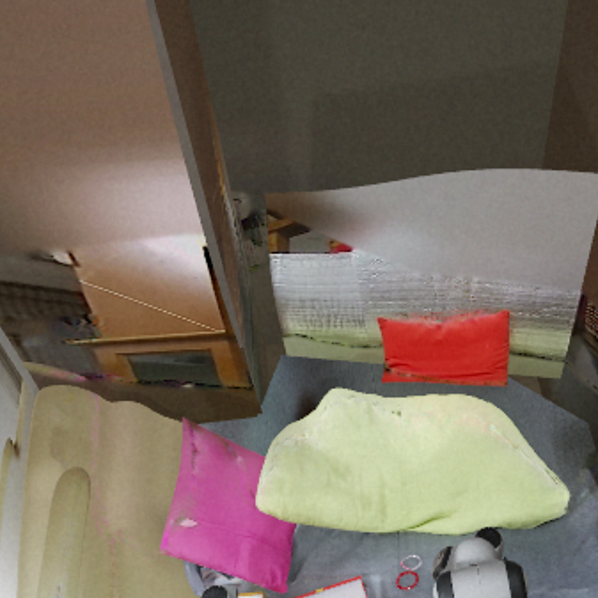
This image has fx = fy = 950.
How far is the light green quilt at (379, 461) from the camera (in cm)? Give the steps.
Physical size: about 87.2 cm
Edges: (266, 456), (549, 469)
Size in pixels = sqrt((549 - 266)^2 + (469 - 456)^2) = 283 px
Distance = focal length * physical size / size in pixels = 950 * 87.2 / 283 = 292.7 cm
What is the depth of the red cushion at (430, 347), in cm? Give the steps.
Physical size: about 41.4 cm
Edges: (383, 347), (508, 347)
Size in pixels = 508 - 383 = 125 px
Distance = focal length * physical size / size in pixels = 950 * 41.4 / 125 = 314.6 cm
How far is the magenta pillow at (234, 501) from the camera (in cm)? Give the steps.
Physical size: about 37.0 cm
Edges: (222, 572), (244, 449)
Size in pixels = sqrt((244 - 222)^2 + (572 - 449)^2) = 125 px
Distance = focal length * physical size / size in pixels = 950 * 37.0 / 125 = 281.2 cm
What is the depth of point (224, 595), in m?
2.38
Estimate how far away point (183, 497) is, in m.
2.76
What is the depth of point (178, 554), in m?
2.72
